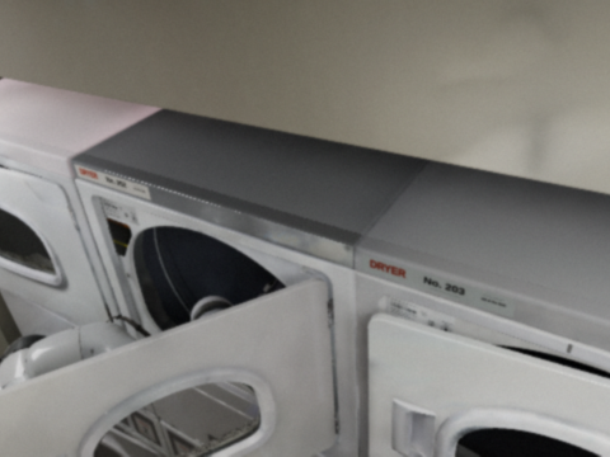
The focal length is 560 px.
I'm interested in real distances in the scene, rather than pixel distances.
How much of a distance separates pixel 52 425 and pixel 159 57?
0.584 metres

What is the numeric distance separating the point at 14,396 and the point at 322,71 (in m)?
0.616

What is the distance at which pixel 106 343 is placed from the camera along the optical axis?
1.036 m

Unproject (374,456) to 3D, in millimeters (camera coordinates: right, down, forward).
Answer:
(127, 420, 1039)

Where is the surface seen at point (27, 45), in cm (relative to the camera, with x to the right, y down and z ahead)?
(-51.8, -34.3, 101.9)

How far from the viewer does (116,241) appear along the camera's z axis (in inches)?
50.22

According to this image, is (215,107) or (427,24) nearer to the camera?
(427,24)

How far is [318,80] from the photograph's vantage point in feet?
2.376

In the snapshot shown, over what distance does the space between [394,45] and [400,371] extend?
491 millimetres

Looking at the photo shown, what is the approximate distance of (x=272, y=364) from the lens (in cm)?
97.1

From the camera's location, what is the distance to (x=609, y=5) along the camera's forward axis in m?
0.519

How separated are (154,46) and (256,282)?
0.985 metres

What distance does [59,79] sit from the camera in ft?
3.358

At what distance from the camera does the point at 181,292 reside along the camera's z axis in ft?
5.054

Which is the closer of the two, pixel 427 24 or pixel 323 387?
pixel 427 24

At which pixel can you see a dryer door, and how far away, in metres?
[40, 231], 1.381 metres

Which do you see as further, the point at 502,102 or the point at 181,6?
the point at 181,6

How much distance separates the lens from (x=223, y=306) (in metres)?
1.107
